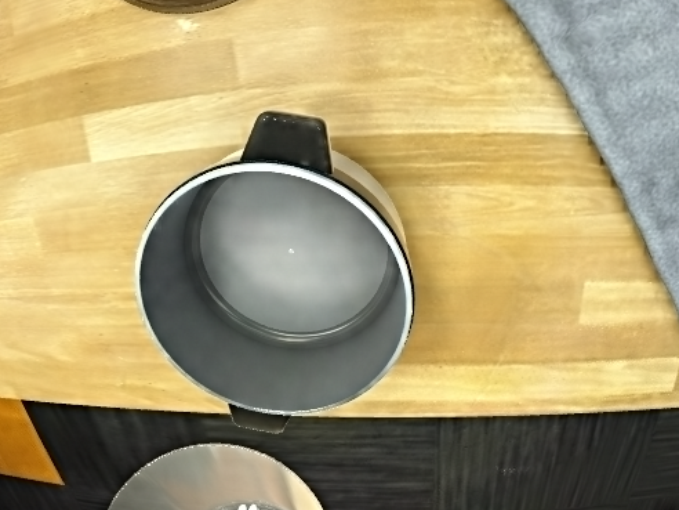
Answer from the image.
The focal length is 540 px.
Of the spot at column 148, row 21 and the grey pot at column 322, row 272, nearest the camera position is the spot at column 148, row 21.
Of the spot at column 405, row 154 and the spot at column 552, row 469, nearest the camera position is the spot at column 405, row 154.
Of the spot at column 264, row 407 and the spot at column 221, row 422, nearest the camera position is the spot at column 264, row 407.
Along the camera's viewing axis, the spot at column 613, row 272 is 10.5 inches out.
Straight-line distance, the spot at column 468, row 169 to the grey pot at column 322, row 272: 3.6 inches.
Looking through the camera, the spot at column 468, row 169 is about 10.0 inches away.
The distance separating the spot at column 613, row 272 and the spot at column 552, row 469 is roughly 49.0 inches.
